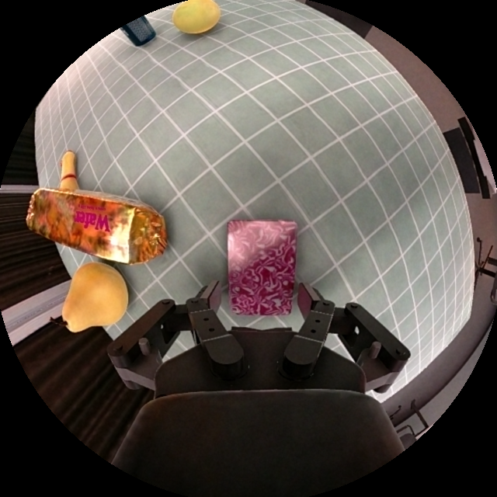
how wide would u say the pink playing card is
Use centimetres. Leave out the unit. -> 5.7
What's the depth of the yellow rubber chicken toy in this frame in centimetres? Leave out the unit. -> 12.9
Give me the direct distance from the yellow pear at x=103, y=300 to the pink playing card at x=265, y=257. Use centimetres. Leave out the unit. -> 15.7
